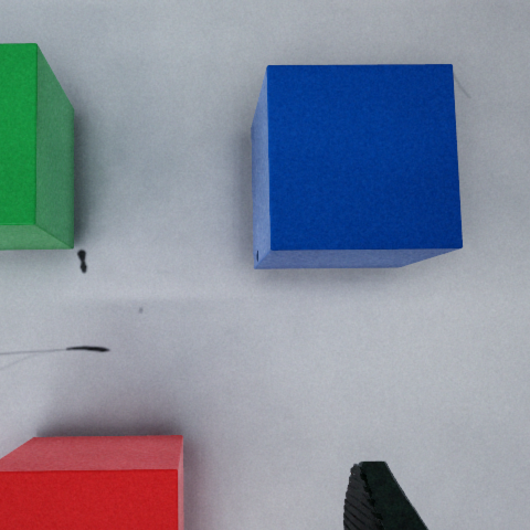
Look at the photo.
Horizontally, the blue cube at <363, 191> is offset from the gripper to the right.
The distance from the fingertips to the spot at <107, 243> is 10.6 cm.
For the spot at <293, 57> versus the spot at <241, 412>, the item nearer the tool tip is the spot at <241, 412>.
